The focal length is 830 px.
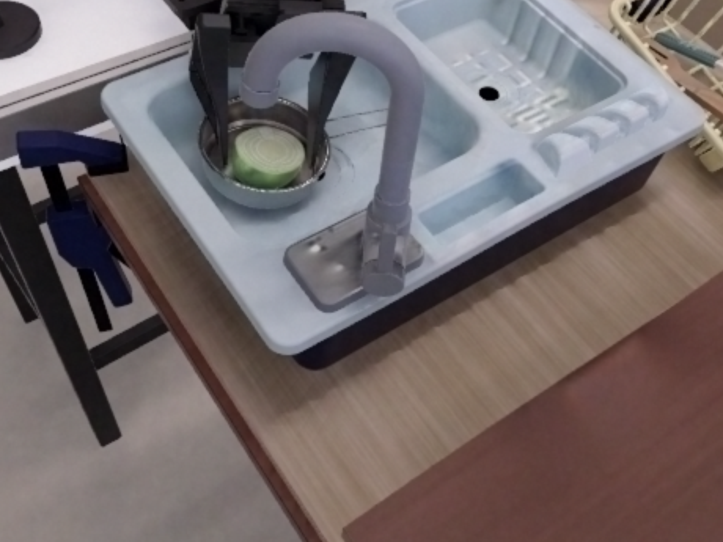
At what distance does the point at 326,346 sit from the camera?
0.54 m

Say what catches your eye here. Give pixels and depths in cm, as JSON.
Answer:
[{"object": "grey faucet", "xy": [359, 32], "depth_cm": 38.8}, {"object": "green halved vegetable", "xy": [256, 164], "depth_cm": 59.8}, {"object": "yellow dish rack", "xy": [638, 44], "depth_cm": 70.6}]

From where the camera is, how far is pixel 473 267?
0.59m

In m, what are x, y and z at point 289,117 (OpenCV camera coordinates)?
(-0.057, -0.124, 0.663)

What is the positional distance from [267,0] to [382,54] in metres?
0.18

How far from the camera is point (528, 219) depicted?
22.53 inches

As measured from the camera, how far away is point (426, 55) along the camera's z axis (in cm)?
65.8

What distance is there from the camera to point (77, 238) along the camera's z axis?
731 millimetres

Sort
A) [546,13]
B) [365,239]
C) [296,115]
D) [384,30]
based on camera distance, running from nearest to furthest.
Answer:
[384,30], [365,239], [296,115], [546,13]

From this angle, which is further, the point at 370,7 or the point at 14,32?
the point at 14,32

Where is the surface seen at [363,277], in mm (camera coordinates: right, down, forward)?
(1, 4, 490)

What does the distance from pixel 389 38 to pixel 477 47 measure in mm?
380

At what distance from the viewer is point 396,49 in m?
0.40

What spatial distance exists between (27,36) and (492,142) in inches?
17.94

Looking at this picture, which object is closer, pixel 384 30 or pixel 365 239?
pixel 384 30

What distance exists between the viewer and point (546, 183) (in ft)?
1.93

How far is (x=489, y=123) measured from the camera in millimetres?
619

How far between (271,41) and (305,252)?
16.5 centimetres
